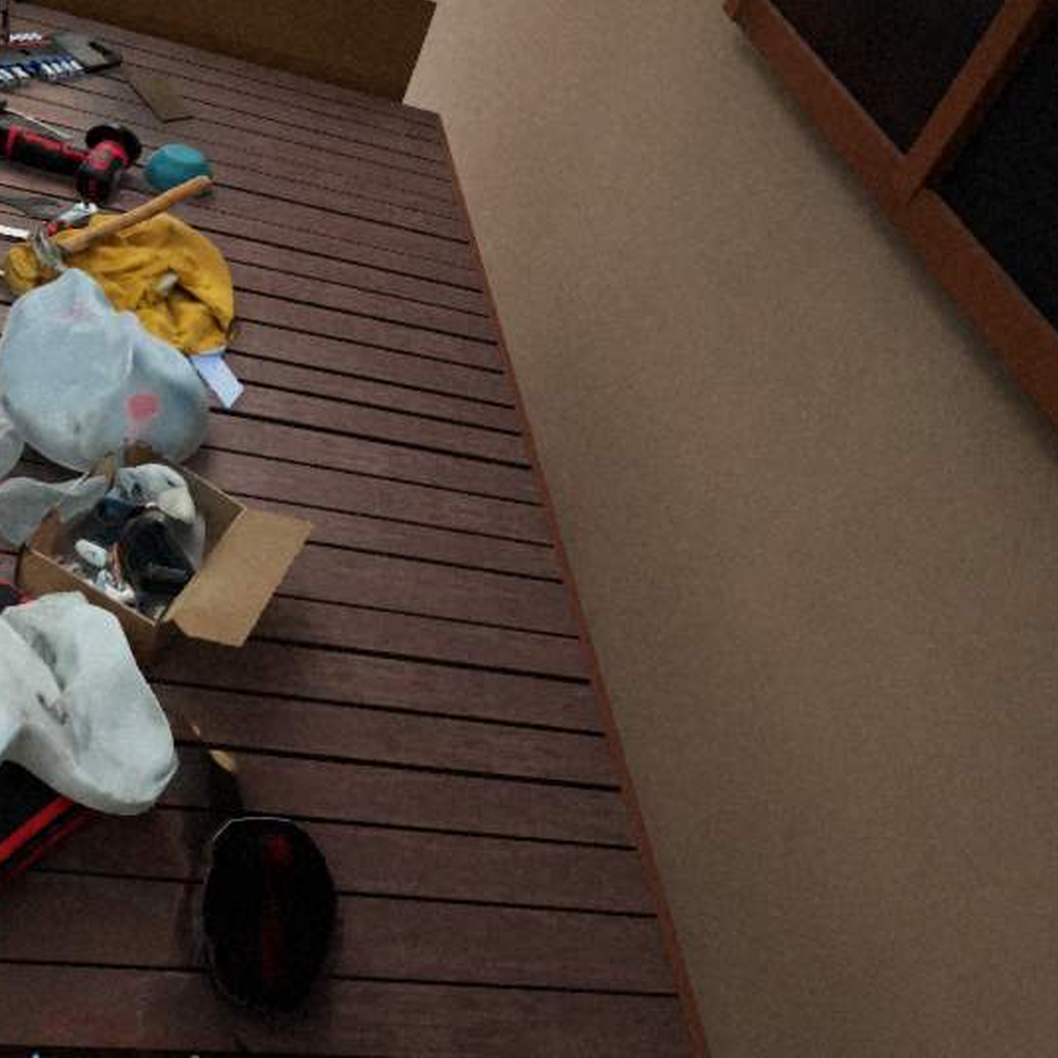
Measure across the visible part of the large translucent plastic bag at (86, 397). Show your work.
Real span ≈ 16.8 cm
Edge pixels: (41, 452), (144, 329)
Span in pixels = √((144 - 41)² + (452 - 329)²) = 160 px
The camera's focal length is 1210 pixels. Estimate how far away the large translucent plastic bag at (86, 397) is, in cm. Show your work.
Distance = focal length × real span / span in pixels = 1210 × 16.8 / 160 = 127.0 cm
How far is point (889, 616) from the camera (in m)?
1.443
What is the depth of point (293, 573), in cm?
132.9
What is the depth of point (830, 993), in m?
1.434
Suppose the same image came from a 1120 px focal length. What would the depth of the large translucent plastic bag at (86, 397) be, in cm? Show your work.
Distance = focal length × real span / span in pixels = 1120 × 16.8 / 160 = 117.6 cm
